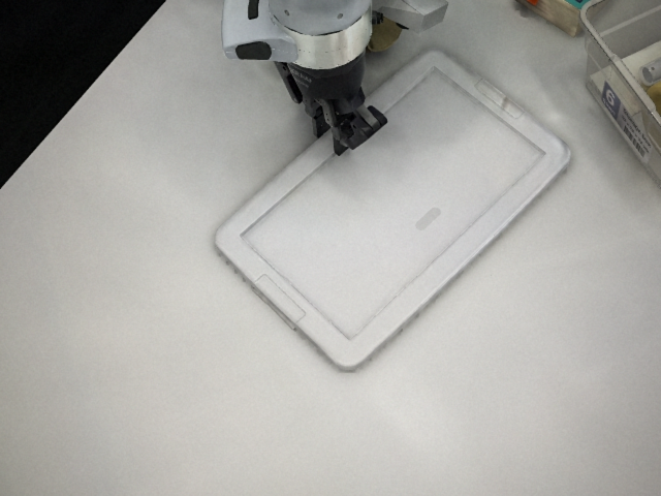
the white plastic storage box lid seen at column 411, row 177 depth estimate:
94.3 centimeters
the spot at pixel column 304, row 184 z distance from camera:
94.7 centimeters
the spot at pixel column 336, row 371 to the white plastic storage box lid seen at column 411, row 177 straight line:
21.9 centimeters
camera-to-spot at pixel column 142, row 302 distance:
90.9 centimeters
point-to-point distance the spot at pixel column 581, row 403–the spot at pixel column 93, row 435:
45.7 centimeters
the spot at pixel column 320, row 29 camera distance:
73.5 centimeters
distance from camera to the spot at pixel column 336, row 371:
87.0 centimeters
